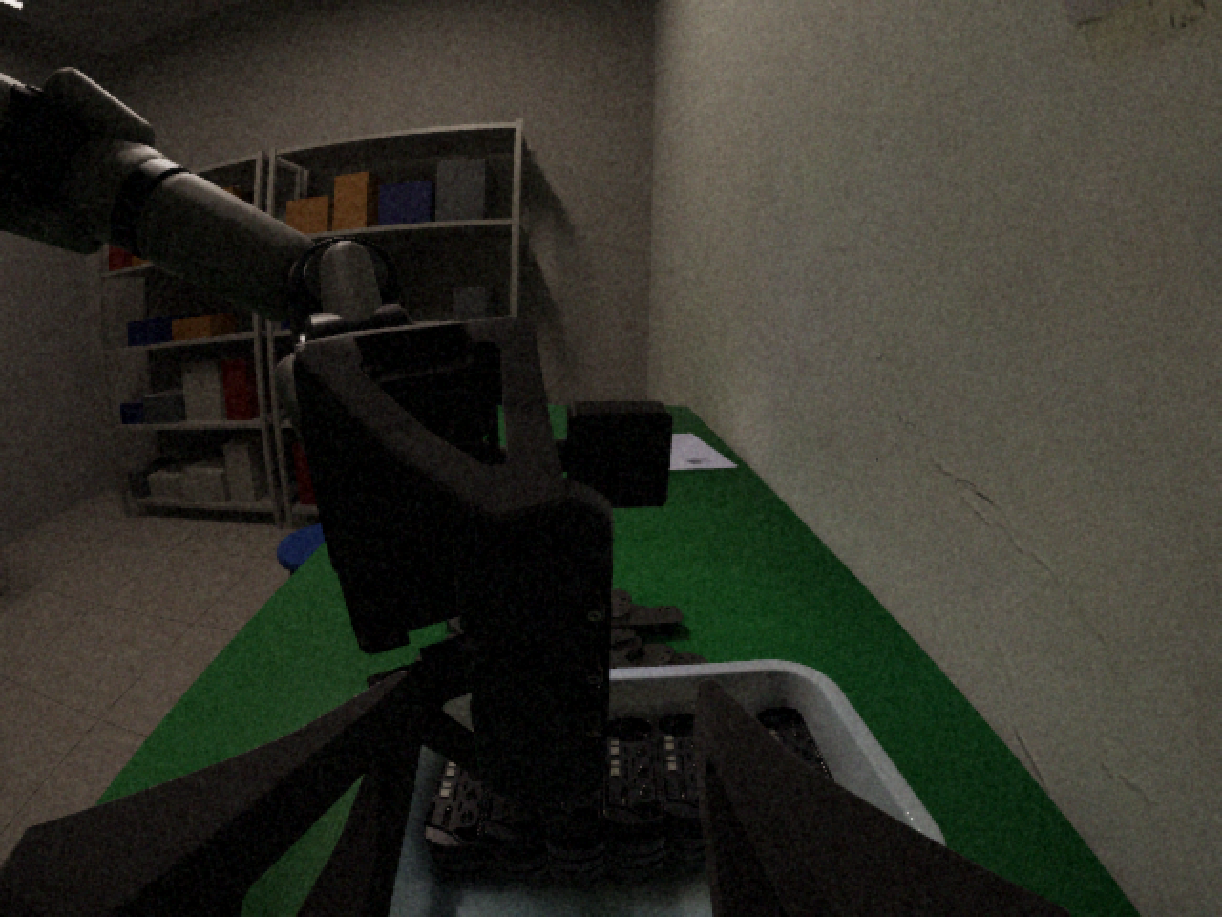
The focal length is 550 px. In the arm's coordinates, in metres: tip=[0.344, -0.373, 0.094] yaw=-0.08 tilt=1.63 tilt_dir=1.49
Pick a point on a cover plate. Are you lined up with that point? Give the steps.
Cover plate: at (657, 618)
Where the gripper would land if lowered vertically: below the image
Offset right in the image ≈ 0.061 m
Offset up in the image ≈ 0.379 m
Image right, in the arm's axes = (cos(yaw), sin(yaw)) = (cos(-0.08), sin(-0.08)) = (0.997, -0.080)
Image up, in the arm's axes = (-sin(yaw), cos(yaw)) = (0.080, 0.997)
Move = offset right × image right + offset up × image up = 0.061 × (0.997, -0.080) + 0.379 × (0.080, 0.997) = (0.091, 0.373) m
Goal = tip + move = (0.344, -0.373) + (0.091, 0.373) = (0.435, 0.000) m
Distance to move = √(0.091² + 0.373²) = 0.384 m
Lined up (within 0.02 m)? 0.384 ≥ 0.02, so no
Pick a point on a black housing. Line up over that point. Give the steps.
Black housing: at (631, 738)
Where the gripper would land if lowered vertically: below the image
Offset right in the image ≈ 0.028 m
Offset up in the image ≈ 0.182 m
Image right, in the arm's axes = (cos(yaw), sin(yaw)) = (cos(-0.08), sin(-0.08)) = (0.997, -0.080)
Image up, in the arm's axes = (-sin(yaw), cos(yaw)) = (0.080, 0.997)
Move = offset right × image right + offset up × image up = 0.028 × (0.997, -0.080) + 0.182 × (0.080, 0.997) = (0.042, 0.179) m
Goal = tip + move = (0.344, -0.373) + (0.042, 0.179) = (0.386, -0.194) m
Distance to move = √(0.042² + 0.179²) = 0.184 m
Lined up before the move (within 0.02 m)? 0.184 ≥ 0.02, so no
